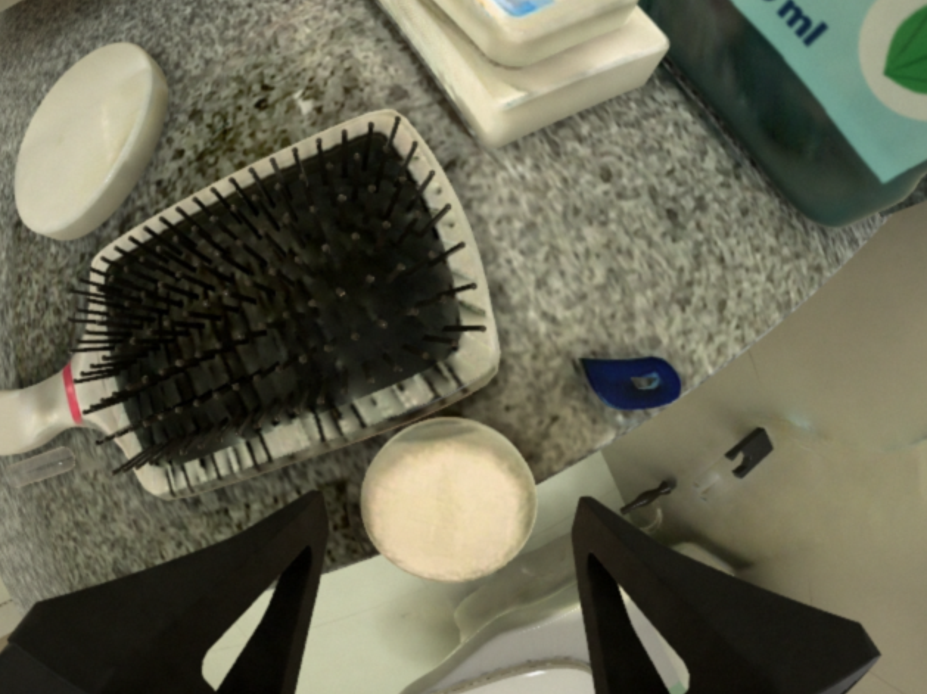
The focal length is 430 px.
How far apart are the fingertips and the white hairbrush at column 186, row 341?
3.2 inches
Which lies nearer to the arm's fingertips, the small dark blue teardrop at column 619, row 382 or the white round lid at column 90, row 179?
the small dark blue teardrop
Please tell me how far I should go up or down in the gripper's frame to center on the spot at pixel column 470, row 93.
up: 4.1 inches
Fingertips to the spot at pixel column 663, row 125, what's the distance?
5.4 inches
Fingertips to the spot at pixel column 294, row 120: how far?
5.0 inches
